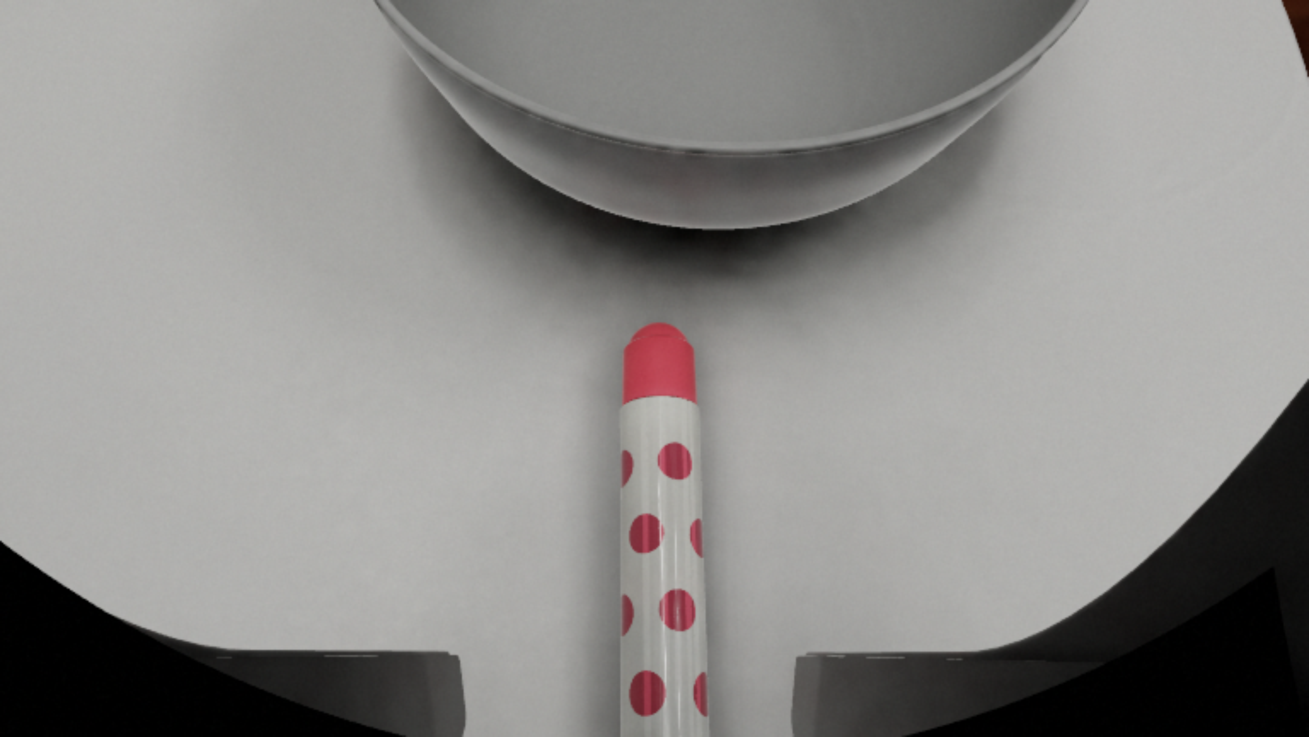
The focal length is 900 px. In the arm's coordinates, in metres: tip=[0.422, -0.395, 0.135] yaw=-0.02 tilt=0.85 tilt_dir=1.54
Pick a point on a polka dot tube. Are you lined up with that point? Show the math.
Polka dot tube: at (679, 674)
Spot straight below the gripper: (633, 710)
Error right in the picture ≈ 0.009 m
Error up in the picture ≈ 0.006 m
Picture right, in the arm's axes = (cos(yaw), sin(yaw)) = (cos(-0.02), sin(-0.02)) = (1.000, -0.020)
Picture up, in the arm's axes = (-sin(yaw), cos(yaw)) = (0.020, 1.000)
Move = error right × picture right + error up × picture up = 0.009 × (1.000, -0.020) + 0.006 × (0.020, 1.000) = (0.009, 0.006) m
Goal = tip + move = (0.422, -0.395) + (0.009, 0.006) = (0.431, -0.389) m
Distance to move = √(0.009² + 0.006²) = 0.011 m
Lined up (within 0.02 m)? 0.011 < 0.02, so yes
